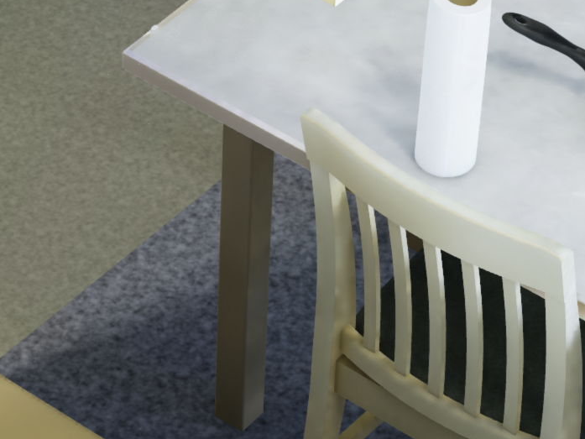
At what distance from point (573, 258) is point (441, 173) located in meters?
0.334

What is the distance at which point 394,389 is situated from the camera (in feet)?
15.804

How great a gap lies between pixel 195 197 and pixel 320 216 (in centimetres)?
104.8

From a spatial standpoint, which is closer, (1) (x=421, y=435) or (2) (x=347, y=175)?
(2) (x=347, y=175)

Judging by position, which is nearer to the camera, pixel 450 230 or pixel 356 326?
pixel 450 230

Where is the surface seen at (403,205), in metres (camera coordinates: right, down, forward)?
(0.143, -0.018, 4.472)

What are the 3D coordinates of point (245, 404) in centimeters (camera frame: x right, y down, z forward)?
(-7.2, 28.3, 530.3)

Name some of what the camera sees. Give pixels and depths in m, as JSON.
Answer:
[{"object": "white paper towel roll", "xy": [446, 136], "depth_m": 4.612}, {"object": "wooden chair", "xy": [558, 402], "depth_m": 4.598}]

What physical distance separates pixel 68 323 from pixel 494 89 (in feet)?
3.314

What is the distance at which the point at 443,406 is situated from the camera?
15.621ft

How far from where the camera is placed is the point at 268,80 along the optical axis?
4.796 metres

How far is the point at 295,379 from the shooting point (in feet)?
17.808

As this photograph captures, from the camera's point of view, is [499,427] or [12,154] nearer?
[499,427]

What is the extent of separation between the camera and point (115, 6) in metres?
6.080

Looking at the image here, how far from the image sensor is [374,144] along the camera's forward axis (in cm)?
470.6

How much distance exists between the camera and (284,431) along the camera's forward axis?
17.541ft

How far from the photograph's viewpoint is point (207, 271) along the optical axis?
5.600m

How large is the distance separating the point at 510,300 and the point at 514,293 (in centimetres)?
2.3
